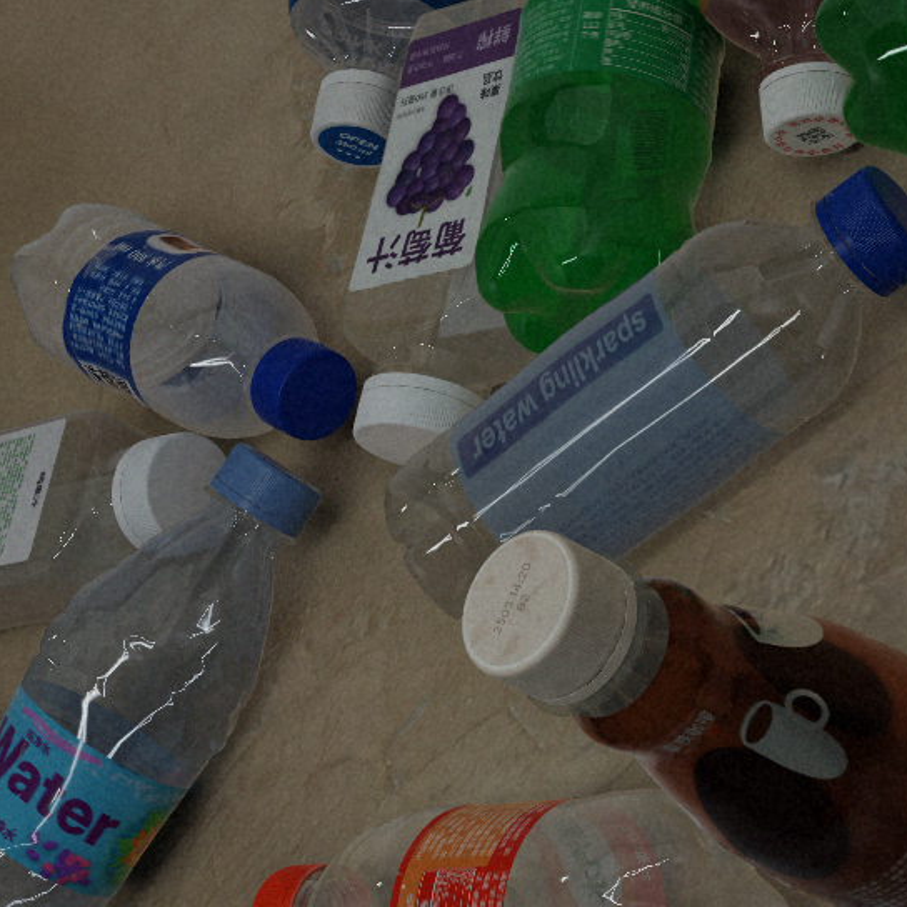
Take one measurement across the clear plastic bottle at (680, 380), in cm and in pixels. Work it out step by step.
Real span: about 15.0 cm
Edge pixels: (416, 582), (851, 251)
Apparent span = sqrt((851 - 416)^2 + (582 - 251)^2) = 547 px
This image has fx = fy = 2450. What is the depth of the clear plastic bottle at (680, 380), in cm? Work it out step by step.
Depth = focal length * real span / apparent span = 2450 * 15.0 / 547 = 67.2 cm
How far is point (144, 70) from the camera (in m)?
0.98
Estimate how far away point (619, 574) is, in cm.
47.6
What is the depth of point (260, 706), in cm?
76.3
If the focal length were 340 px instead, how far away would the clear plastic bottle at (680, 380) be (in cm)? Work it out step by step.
Depth = focal length * real span / apparent span = 340 * 15.0 / 547 = 9.3 cm
